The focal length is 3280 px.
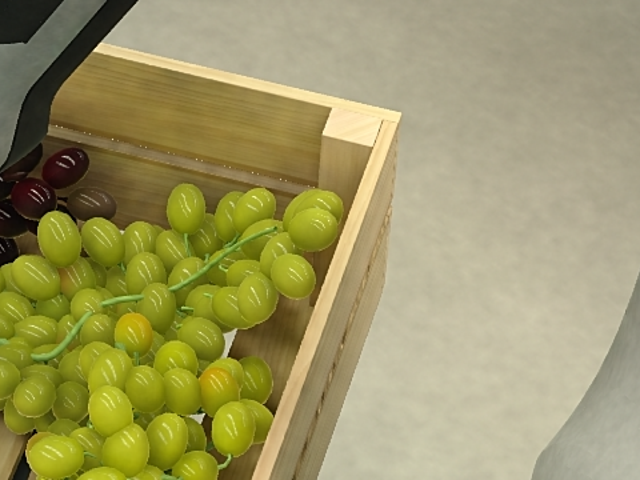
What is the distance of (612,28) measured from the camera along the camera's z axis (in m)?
2.532

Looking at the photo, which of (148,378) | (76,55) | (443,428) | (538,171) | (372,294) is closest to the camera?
(76,55)

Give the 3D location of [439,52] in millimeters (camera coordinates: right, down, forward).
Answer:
(91, -143, 2505)

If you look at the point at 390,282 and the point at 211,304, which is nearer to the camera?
the point at 211,304

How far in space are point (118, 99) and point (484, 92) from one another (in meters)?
0.859

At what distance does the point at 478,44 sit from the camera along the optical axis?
2513 millimetres

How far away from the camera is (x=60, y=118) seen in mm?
1674

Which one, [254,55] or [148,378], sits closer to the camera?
[148,378]

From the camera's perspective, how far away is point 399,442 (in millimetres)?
2253

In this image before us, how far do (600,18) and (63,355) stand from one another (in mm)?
990

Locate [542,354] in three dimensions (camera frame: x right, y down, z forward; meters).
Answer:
(0.156, 0.080, 2.312)

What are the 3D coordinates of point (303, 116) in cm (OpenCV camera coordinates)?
(-0.8, -6.1, 162.5)

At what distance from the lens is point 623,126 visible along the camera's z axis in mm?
2464

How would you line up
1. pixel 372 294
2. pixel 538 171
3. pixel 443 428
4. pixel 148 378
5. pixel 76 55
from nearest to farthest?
pixel 76 55
pixel 148 378
pixel 372 294
pixel 443 428
pixel 538 171

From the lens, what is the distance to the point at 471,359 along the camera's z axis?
7.563 feet

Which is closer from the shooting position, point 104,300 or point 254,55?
point 104,300

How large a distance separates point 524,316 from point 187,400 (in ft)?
2.617

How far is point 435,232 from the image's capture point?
7.817 feet

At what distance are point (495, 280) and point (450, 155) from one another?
12.5 cm

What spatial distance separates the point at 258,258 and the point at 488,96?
868 millimetres

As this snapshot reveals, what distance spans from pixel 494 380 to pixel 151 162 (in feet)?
2.174

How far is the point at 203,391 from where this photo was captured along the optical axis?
1569 millimetres

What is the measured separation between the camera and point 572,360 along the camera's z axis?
230.9 centimetres
